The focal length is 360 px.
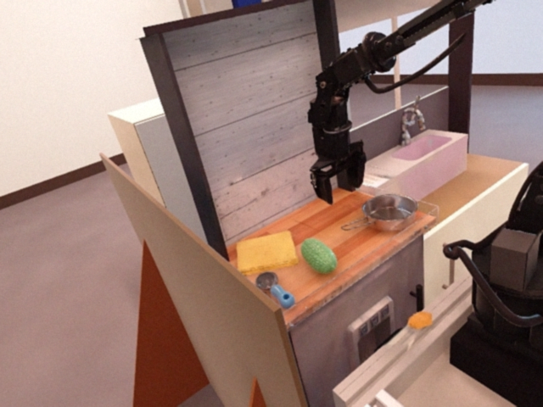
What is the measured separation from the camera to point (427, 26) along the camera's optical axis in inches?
13.51

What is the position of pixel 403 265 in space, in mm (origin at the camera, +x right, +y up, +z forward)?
(247, -117, 673)

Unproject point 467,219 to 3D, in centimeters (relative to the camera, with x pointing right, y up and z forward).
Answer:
(44.0, -3.5, 80.6)

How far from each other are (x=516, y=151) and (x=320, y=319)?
1.89 metres

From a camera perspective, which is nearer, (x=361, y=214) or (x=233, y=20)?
(x=233, y=20)

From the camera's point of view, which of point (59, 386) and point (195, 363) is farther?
point (59, 386)

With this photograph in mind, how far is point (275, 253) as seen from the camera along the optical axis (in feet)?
2.12

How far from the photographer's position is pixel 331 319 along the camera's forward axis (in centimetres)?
59.3

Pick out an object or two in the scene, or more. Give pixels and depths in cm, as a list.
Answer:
- green bitter gourd [316,250]: 57.0 cm
- yellow cloth [269,249]: 66.2 cm
- silver metal pot [384,219]: 68.1 cm

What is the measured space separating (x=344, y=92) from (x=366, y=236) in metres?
0.28

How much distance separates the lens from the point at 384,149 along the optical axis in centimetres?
91.4

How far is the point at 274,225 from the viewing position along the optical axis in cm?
74.5

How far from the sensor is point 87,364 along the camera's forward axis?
1.22 metres

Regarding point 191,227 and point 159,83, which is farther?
point 191,227

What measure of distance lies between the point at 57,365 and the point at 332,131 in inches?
50.88

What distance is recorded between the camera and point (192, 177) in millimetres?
619

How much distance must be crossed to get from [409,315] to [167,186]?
0.81 metres

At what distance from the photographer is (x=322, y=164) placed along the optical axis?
19.90 inches
